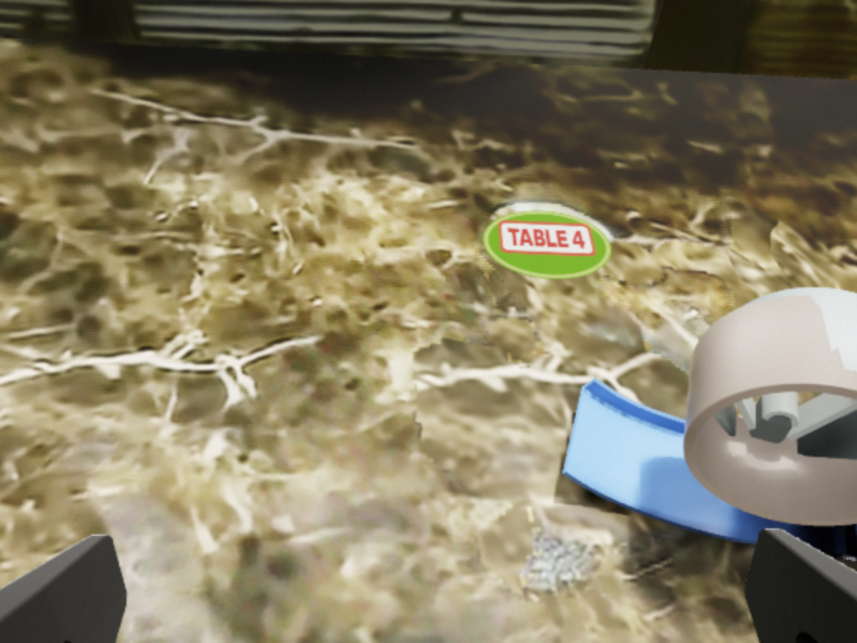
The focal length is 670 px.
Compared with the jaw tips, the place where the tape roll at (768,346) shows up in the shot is higher.
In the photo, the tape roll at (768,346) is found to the right of the gripper.
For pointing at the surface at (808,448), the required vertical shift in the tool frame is down.
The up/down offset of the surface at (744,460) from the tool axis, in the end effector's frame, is 10cm down.
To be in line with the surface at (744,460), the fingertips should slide 13cm right.
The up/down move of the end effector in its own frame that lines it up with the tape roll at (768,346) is 3cm down.
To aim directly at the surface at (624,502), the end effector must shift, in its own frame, down.
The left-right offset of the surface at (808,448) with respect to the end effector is 16cm right.
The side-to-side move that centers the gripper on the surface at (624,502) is 8cm right.
